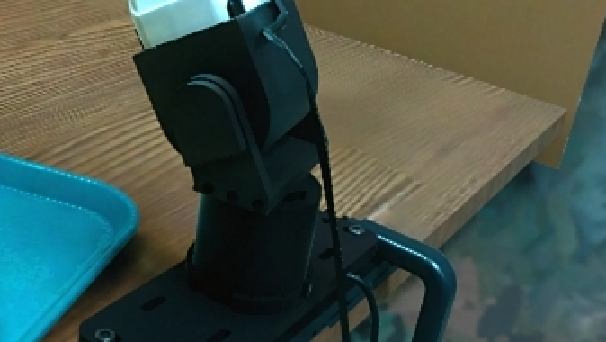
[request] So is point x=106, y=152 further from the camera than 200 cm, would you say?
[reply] No.
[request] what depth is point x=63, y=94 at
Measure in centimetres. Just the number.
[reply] 81.4
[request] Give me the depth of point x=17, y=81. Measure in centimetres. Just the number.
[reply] 82.1
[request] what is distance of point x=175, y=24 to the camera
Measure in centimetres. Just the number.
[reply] 45.8
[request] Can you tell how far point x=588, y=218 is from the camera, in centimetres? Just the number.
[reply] 104.4
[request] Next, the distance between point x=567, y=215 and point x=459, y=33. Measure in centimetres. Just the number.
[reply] 22.5
